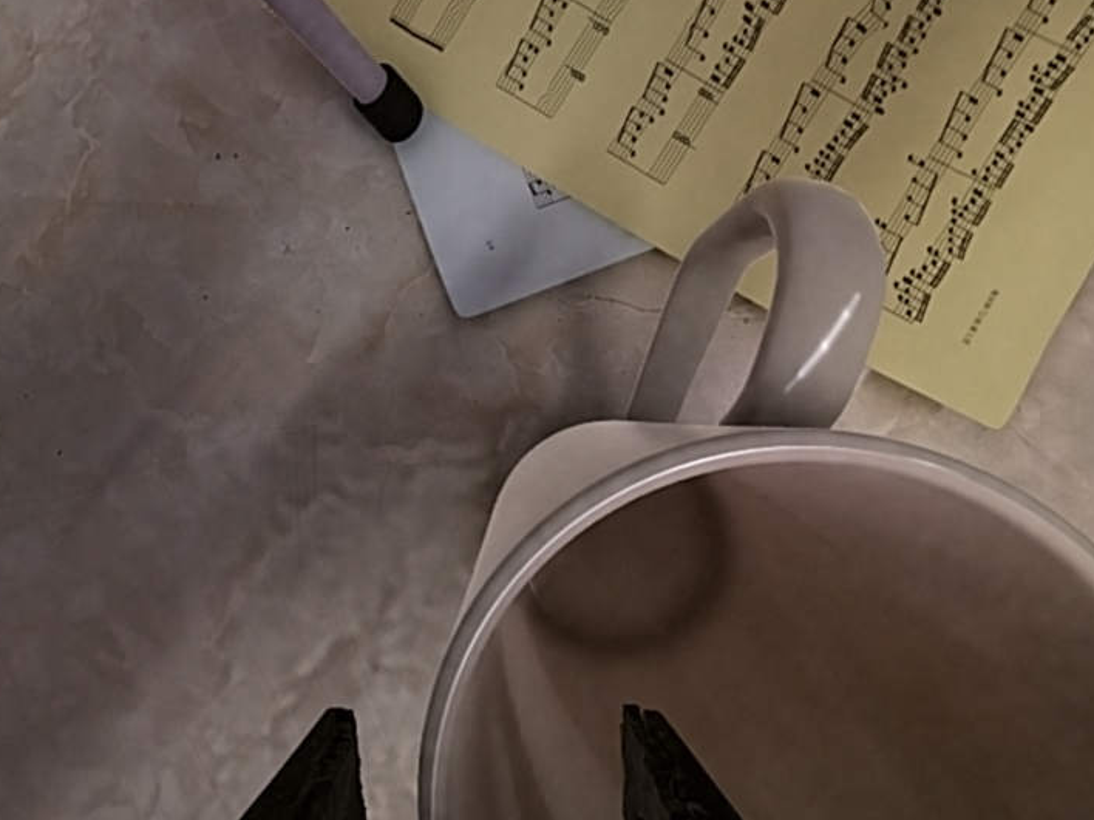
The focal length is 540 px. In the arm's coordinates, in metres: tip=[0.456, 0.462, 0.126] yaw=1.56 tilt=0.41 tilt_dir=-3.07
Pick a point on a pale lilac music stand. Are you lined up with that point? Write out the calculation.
Pale lilac music stand: pixel (300, 6)
Going straight down, the gripper lands at: (506, 571)
Gap right in the picture ≈ -0.056 m
Gap up in the picture ≈ 0.167 m
Picture right, in the arm's axes = (cos(yaw), sin(yaw)) = (cos(1.56), sin(1.56)) = (0.011, 1.000)
Picture up, in the arm's axes = (-sin(yaw), cos(yaw)) = (-1.000, 0.011)
Move = gap right × picture right + gap up × picture up = -0.056 × (0.011, 1.000) + 0.167 × (-1.000, 0.011) = (-0.168, -0.054) m
Goal = tip + move = (0.456, 0.462) + (-0.168, -0.054) = (0.288, 0.408) m
Length of the move = √((-0.168)² + (-0.054)²) = 0.176 m
Lined up (within 0.02 m)? 0.176 ≥ 0.02, so no
